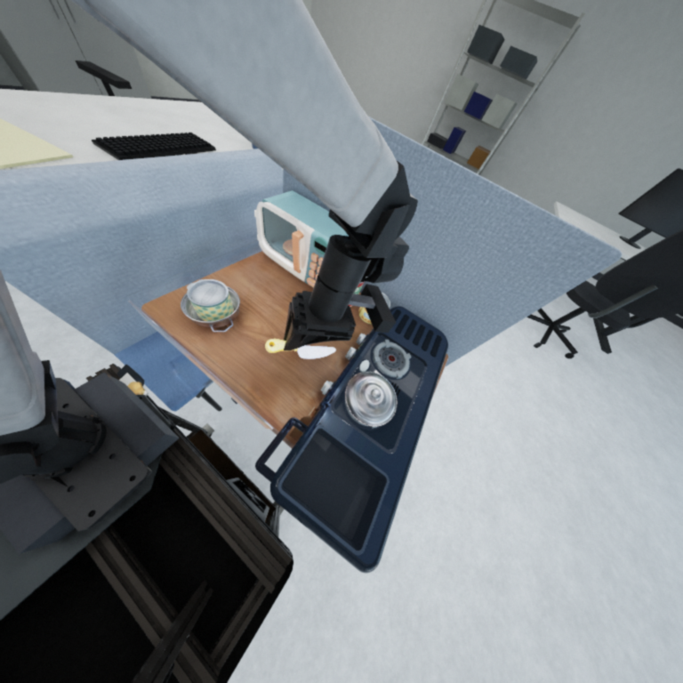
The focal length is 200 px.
<question>point 293,459 further from lens than the silver pot lid at 374,401</question>
<answer>no</answer>
<question>Looking at this photo, would you say point 281,61 is nearer to the camera than the dark blue toy stove at 341,474?</question>
<answer>yes</answer>
<question>Figure out whether point 84,467 or point 213,54 is nearer the camera.</question>
<answer>point 213,54</answer>
